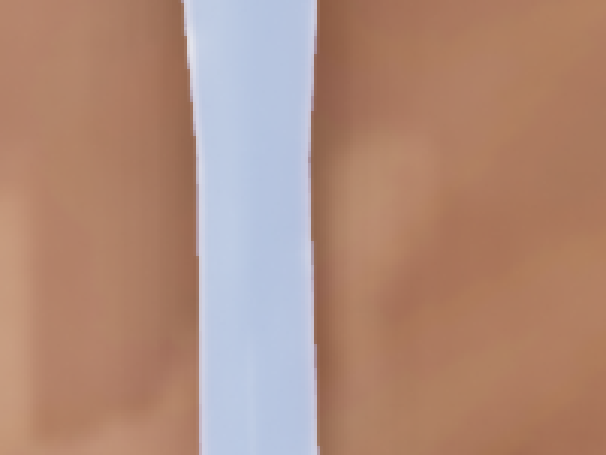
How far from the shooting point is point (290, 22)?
0.113 meters

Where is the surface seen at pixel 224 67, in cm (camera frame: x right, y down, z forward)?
(-0.4, -0.8, 11.4)

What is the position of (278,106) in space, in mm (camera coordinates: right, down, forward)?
(-1, -6, 115)

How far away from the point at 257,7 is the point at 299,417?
1.00 inches

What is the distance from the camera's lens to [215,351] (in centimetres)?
12.2

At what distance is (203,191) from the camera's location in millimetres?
119

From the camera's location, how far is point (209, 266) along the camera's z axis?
4.74 inches

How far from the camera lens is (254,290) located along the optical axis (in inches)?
4.71

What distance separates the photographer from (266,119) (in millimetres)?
115

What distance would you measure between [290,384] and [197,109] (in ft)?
0.055

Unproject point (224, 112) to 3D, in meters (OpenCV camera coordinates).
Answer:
(-0.004, -0.006, 0.115)

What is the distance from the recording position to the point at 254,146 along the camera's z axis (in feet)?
0.379

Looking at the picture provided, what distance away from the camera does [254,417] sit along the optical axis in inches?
4.84

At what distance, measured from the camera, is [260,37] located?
0.113 meters
